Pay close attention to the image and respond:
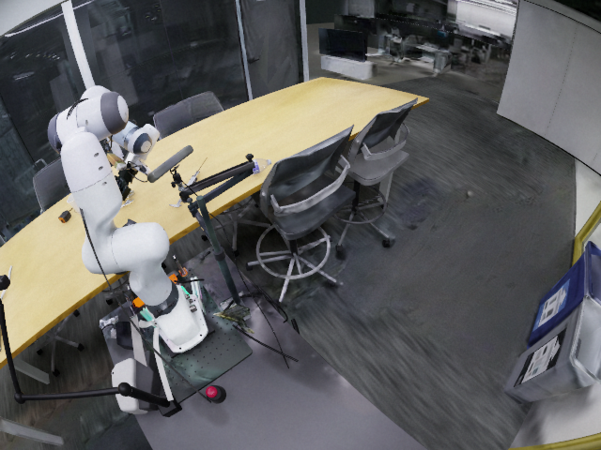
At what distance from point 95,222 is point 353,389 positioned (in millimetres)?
786

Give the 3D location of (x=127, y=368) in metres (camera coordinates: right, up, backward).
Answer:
(-0.532, -0.443, -0.636)

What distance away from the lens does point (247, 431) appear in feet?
1.949

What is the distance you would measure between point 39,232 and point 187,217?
1.021 meters

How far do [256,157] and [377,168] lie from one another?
2.662 ft

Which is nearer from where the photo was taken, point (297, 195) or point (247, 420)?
point (247, 420)

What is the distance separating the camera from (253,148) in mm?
1346

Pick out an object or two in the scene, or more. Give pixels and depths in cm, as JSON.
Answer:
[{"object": "tall chair", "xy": [305, 190], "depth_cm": 155.8}]

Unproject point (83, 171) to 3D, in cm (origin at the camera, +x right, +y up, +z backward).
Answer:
(-43.6, 10.8, -41.7)

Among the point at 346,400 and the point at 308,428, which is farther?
the point at 346,400

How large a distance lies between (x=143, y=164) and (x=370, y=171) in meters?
1.296

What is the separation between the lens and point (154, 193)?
1.150 metres

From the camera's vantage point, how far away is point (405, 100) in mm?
1759

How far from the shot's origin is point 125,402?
561 millimetres

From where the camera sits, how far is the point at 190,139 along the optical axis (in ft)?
4.914

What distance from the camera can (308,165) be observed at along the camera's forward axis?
116.9 cm

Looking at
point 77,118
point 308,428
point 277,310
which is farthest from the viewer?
point 277,310

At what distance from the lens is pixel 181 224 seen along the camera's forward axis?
99.5 cm
